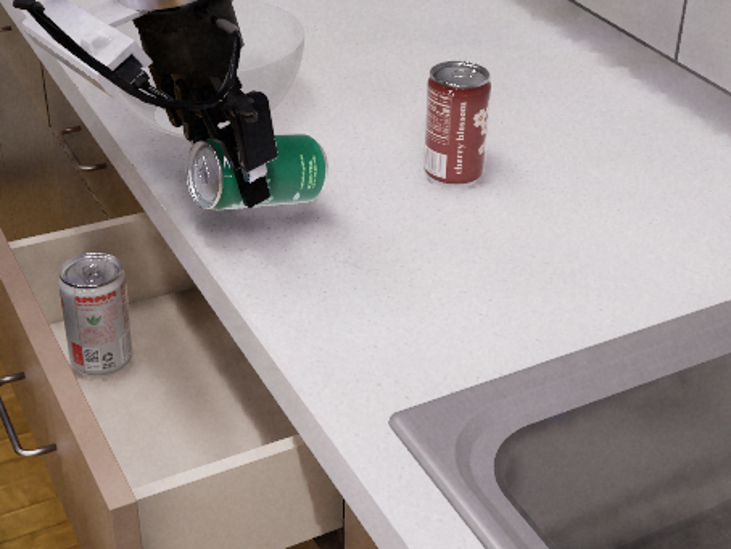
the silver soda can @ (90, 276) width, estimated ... 5.5 cm
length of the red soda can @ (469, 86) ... 11.5 cm
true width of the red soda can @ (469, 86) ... 5.6 cm
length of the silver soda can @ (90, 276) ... 11.4 cm
